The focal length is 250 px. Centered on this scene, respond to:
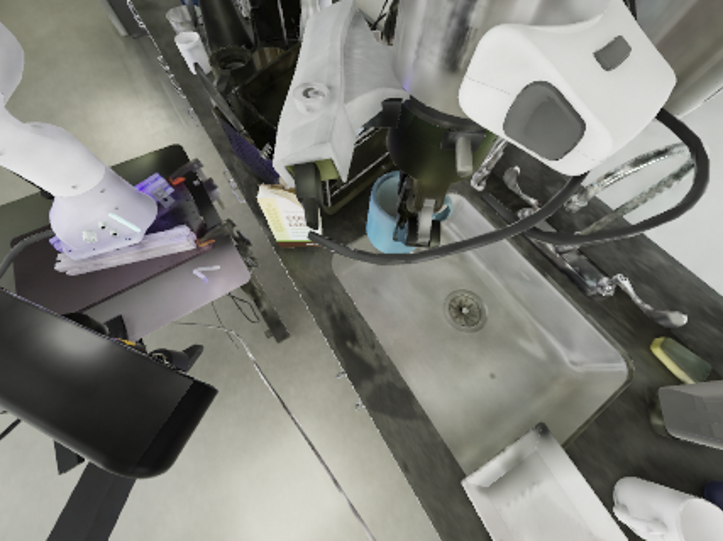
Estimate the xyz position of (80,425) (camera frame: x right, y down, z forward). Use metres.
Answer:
(-0.097, 0.053, 0.083)

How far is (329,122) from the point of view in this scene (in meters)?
0.115

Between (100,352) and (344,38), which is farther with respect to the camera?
(344,38)

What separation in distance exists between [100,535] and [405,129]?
333 millimetres

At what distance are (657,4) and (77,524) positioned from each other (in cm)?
62.3

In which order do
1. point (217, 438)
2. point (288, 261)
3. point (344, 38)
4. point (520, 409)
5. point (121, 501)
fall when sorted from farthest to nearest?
point (217, 438) → point (520, 409) → point (288, 261) → point (121, 501) → point (344, 38)

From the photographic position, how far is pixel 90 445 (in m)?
0.080

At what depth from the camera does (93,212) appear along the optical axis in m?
0.523

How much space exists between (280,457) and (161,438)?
1.315 meters

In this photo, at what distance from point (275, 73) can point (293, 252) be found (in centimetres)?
39.0

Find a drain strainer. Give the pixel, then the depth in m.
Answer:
[459,310], 0.709 m

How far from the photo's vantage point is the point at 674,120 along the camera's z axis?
0.139m

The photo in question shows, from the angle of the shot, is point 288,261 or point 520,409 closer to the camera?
point 288,261

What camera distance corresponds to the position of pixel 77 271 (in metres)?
0.602

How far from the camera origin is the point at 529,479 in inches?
16.25

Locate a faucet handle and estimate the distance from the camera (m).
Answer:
[674,318], 0.441 m

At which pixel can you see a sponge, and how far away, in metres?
(684, 359), 0.489 metres

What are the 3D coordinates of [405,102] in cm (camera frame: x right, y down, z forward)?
(2.4, -9.5, 14.3)

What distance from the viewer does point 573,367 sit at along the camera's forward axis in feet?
2.034

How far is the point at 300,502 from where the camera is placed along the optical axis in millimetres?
1050
